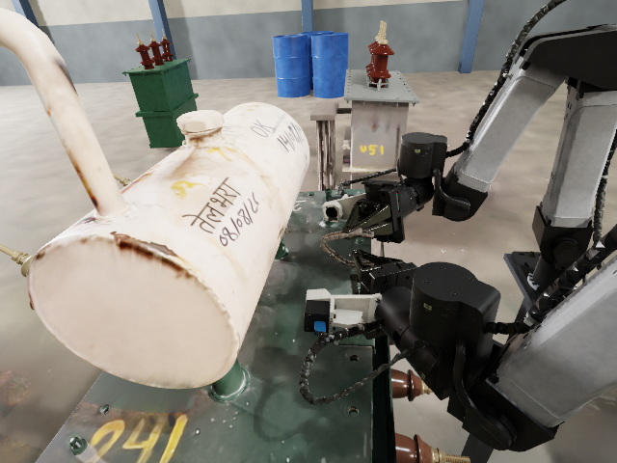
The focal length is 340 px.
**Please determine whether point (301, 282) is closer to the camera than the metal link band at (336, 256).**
no

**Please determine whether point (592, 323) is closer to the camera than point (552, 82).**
yes

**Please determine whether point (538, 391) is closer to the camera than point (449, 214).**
yes

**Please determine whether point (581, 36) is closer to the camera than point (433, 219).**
yes

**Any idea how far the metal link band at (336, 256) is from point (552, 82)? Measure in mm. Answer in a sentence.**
A straight line from the metal link band at (336, 256) to point (552, 82) would be 358mm long.

